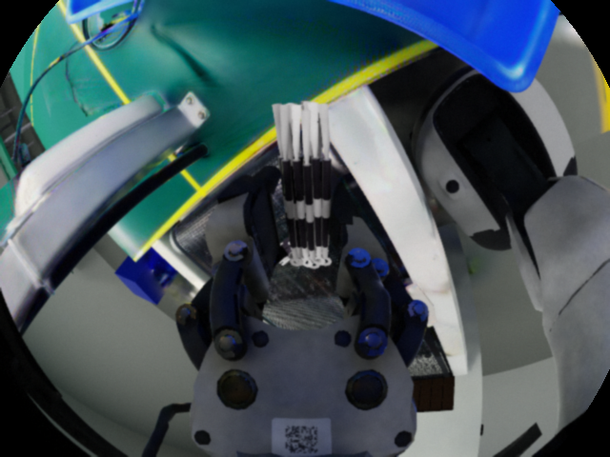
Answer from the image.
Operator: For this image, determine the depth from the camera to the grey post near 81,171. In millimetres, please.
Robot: Approximately 122 mm.
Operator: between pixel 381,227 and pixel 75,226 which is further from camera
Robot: Pixel 381,227.
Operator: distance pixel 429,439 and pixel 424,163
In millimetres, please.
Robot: Approximately 951 mm.
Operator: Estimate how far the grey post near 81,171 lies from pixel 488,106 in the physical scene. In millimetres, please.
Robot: Approximately 971 mm.
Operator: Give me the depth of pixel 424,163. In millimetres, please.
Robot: Approximately 666 mm.
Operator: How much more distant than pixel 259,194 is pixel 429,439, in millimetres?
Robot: Approximately 375 mm.
